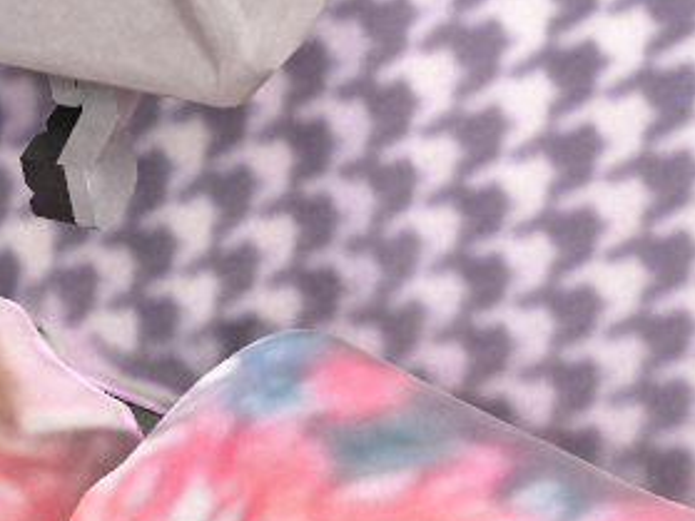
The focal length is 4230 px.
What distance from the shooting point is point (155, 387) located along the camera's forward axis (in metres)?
0.91

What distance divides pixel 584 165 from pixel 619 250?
0.065 ft

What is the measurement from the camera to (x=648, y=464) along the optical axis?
0.86 meters

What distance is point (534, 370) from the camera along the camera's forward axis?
0.85 metres

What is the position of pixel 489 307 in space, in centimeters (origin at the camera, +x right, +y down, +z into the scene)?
(2.9, 1.0, 85.0)

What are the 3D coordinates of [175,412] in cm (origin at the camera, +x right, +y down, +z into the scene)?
(-3.4, 3.0, 84.5)

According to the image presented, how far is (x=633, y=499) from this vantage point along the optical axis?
0.83 meters

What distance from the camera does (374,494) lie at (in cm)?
82.0

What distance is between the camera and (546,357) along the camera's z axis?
2.791 ft

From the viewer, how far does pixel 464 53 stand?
812 millimetres

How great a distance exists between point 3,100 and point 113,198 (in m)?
0.08

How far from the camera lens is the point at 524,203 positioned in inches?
32.56

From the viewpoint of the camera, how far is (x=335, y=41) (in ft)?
2.71

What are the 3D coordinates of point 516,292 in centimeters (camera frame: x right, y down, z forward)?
(3.4, 0.6, 84.3)

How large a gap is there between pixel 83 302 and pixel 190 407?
0.07 metres

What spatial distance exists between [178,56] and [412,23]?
72 mm
